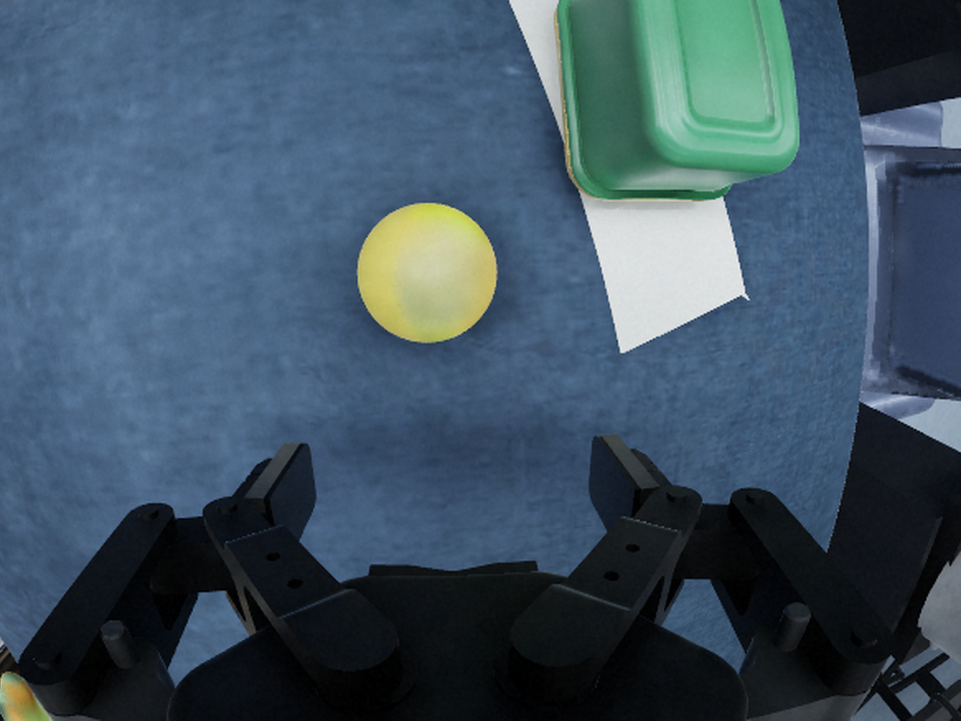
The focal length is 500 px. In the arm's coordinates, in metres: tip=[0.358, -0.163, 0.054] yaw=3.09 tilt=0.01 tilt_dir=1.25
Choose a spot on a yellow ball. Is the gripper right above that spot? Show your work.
Yellow ball: at (429, 291)
Going straight down, the gripper lands at: (450, 396)
Offset right in the image ≈ -0.006 m
Offset up in the image ≈ 0.052 m
Image right, in the arm's axes = (cos(yaw), sin(yaw)) = (cos(3.09), sin(3.09)) = (-0.999, 0.052)
Image up, in the arm's axes = (-sin(yaw), cos(yaw)) = (-0.052, -0.999)
Move = offset right × image right + offset up × image up = -0.006 × (-0.999, 0.052) + 0.052 × (-0.052, -0.999) = (0.003, -0.052) m
Goal = tip + move = (0.358, -0.163) + (0.003, -0.052) = (0.361, -0.215) m
Distance to move = √(0.003² + (-0.052)²) = 0.052 m
Lined up (within 0.02 m)? 0.052 ≥ 0.02, so no
